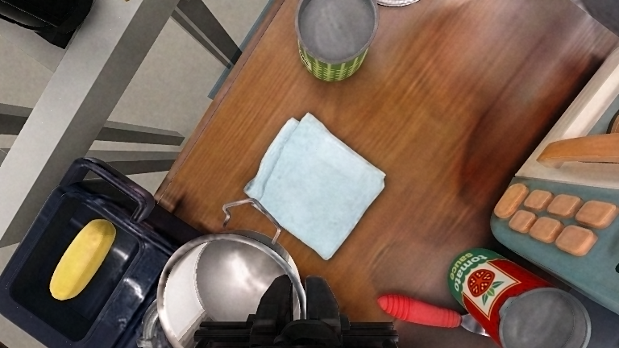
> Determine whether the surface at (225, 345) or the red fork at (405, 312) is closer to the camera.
The surface at (225, 345)
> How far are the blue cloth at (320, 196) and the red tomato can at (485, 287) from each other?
~15.6 cm
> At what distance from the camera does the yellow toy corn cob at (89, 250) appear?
~23.2 cm
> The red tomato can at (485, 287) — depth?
~20.7 cm
